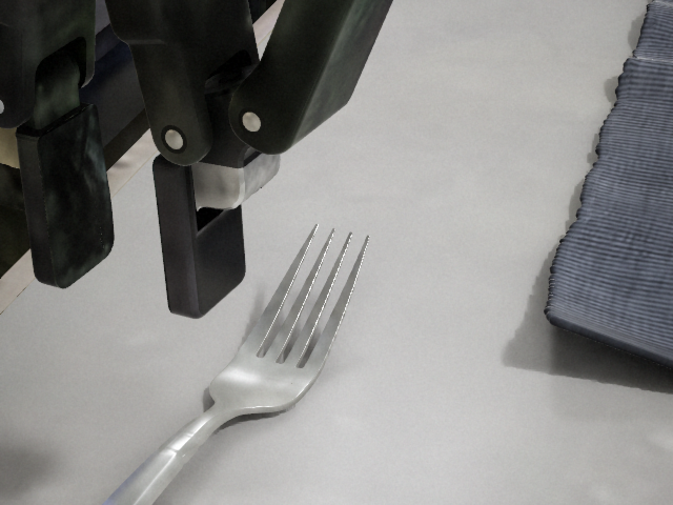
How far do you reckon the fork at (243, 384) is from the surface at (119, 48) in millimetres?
331
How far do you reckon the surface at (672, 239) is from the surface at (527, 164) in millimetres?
74
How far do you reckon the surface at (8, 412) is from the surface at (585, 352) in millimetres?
159
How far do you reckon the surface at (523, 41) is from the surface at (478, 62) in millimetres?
31
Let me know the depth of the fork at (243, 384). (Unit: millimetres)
394
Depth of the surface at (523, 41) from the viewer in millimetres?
619
